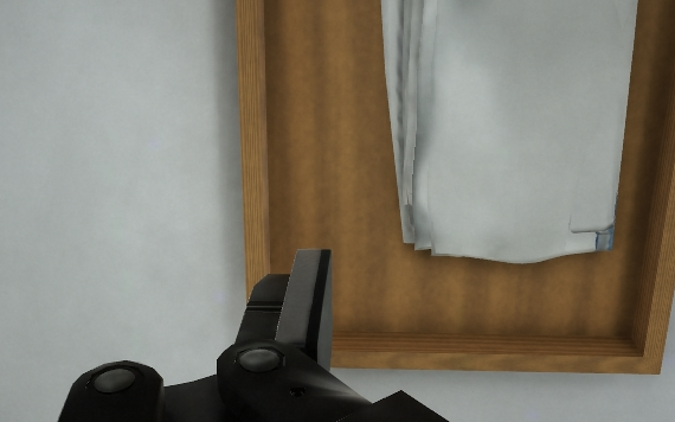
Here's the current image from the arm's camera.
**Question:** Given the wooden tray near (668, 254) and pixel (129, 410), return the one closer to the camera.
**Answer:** pixel (129, 410)

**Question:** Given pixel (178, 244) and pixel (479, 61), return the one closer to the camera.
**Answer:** pixel (479, 61)

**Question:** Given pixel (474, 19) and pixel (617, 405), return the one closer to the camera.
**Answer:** pixel (474, 19)

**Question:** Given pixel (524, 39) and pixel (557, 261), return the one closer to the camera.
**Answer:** pixel (524, 39)

